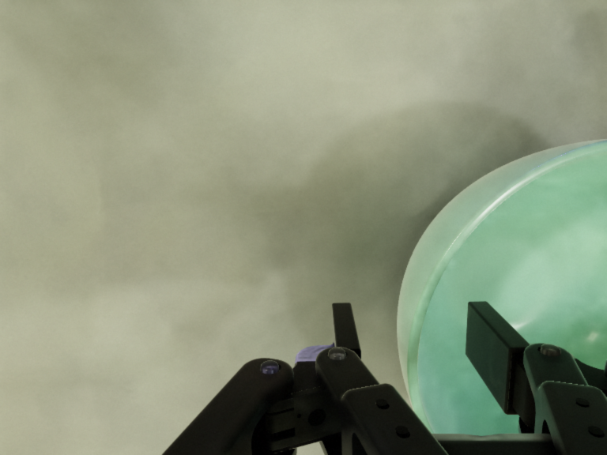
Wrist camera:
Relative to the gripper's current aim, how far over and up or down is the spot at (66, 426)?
left by 6.4 inches, down by 3.0 inches
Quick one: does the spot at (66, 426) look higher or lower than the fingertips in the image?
lower
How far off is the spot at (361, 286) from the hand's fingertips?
2.3 inches
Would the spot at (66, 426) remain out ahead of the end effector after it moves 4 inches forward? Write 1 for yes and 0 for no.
0
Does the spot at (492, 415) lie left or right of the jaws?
right
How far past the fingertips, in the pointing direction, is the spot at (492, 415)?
1.3 inches
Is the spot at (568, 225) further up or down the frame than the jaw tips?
up
